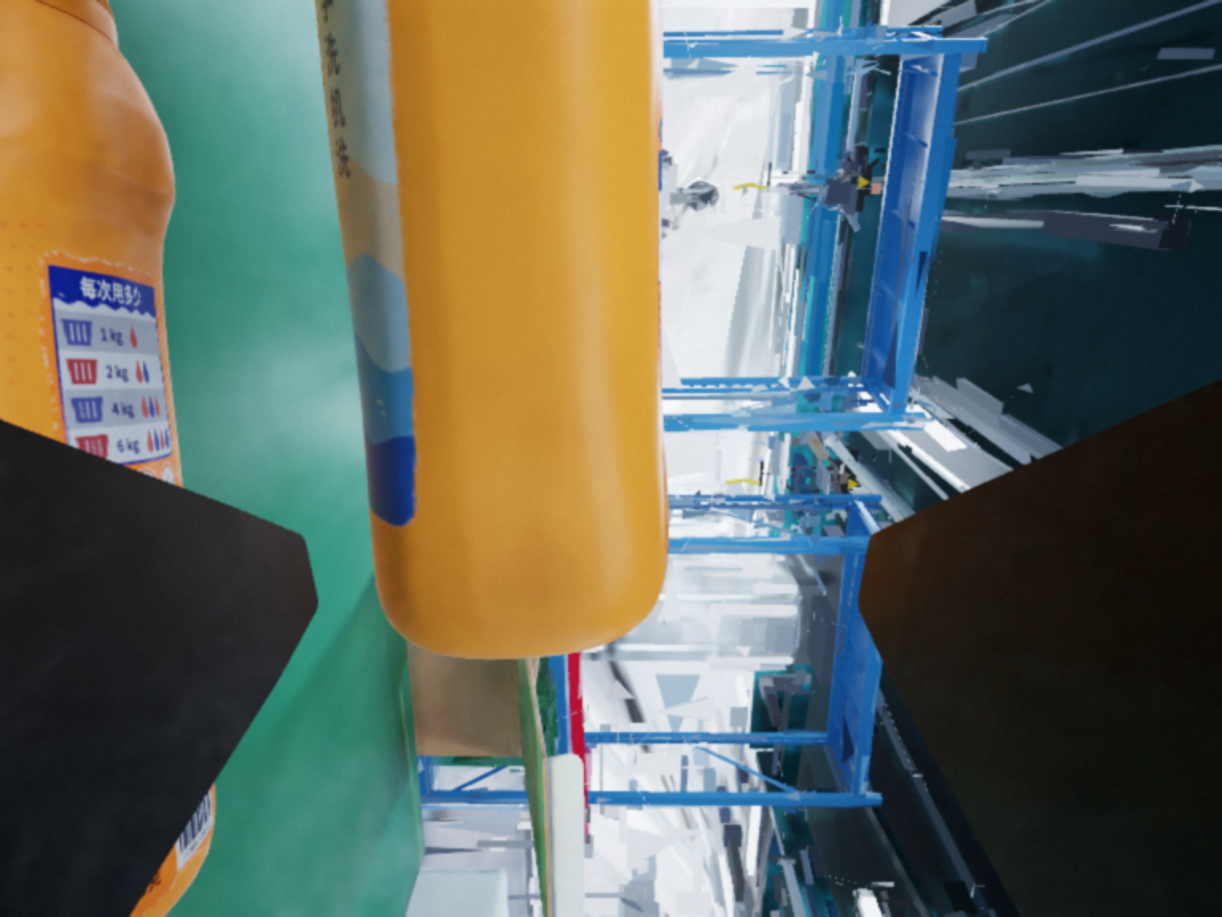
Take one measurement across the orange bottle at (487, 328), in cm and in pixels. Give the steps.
Real size ≈ 6.0 cm
Edge pixels: (353, 330), (661, 326)
Size in pixels = √((661 - 353)² + (330 - 326)²) = 308 px
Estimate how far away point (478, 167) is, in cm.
12.4
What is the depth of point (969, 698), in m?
0.073
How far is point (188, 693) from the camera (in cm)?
7.3
